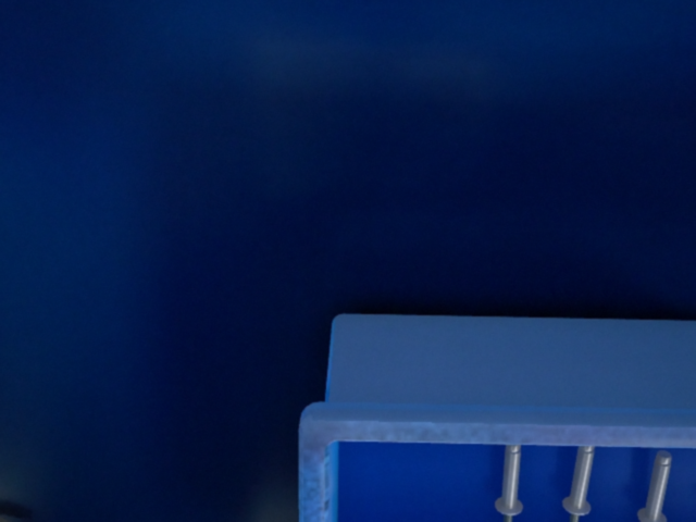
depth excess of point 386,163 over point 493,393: 0.025 meters
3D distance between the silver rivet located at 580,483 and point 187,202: 0.103 meters
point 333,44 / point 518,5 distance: 0.036 meters
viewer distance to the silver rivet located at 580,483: 0.172 meters
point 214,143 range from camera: 0.158 meters
